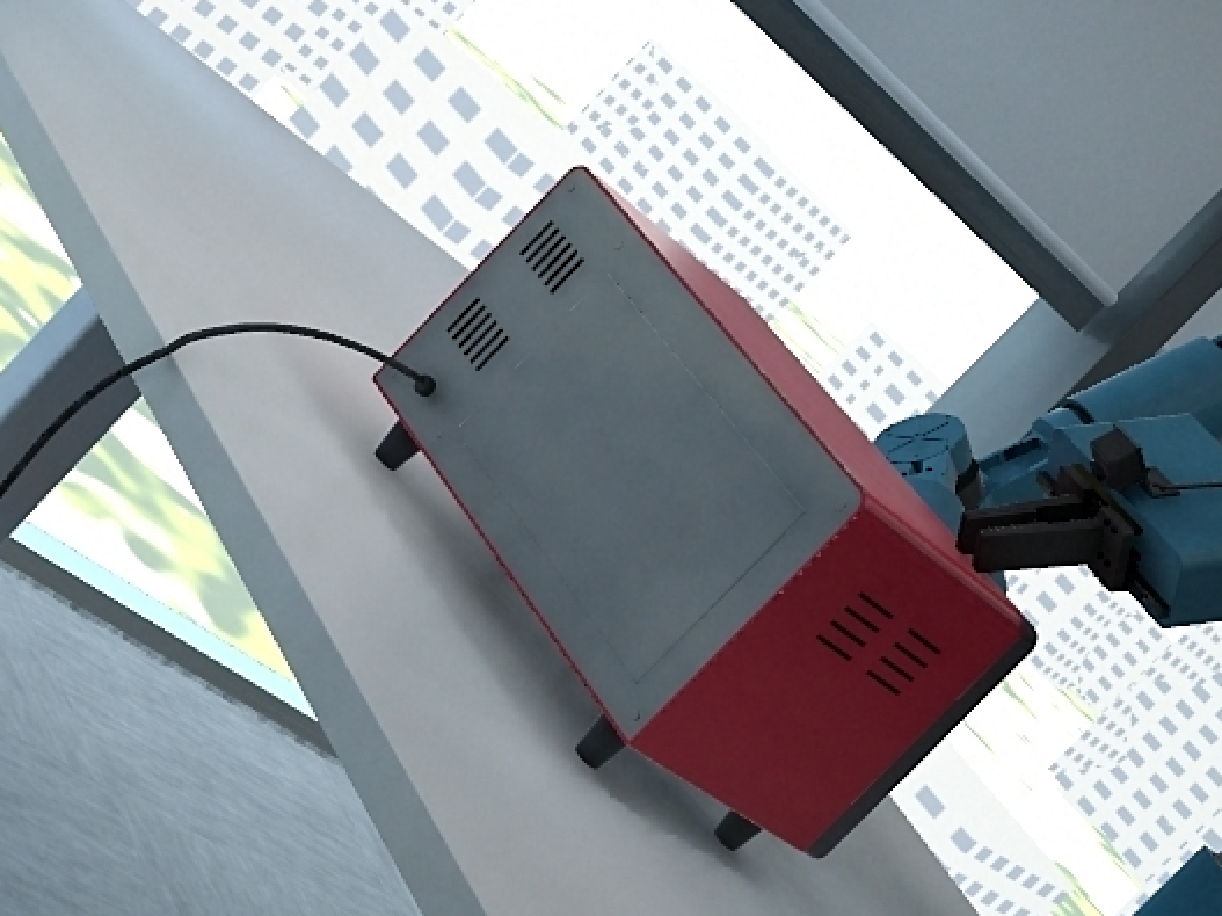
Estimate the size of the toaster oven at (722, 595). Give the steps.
Actual span ~ 37.5 cm
Edge pixels: (452, 291), (894, 788)
Apparent span = sqrt((894 - 452)**2 + (788 - 291)**2) = 665 px
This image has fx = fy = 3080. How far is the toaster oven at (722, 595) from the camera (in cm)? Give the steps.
Distance from the camera = focal length * actual span / apparent span = 3080 * 37.5 / 665 = 173.7 cm
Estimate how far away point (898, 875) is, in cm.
194.9
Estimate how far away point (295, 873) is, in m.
3.426
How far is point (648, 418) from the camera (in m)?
1.609
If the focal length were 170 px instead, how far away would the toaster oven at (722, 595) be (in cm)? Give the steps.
Distance from the camera = focal length * actual span / apparent span = 170 * 37.5 / 665 = 9.6 cm
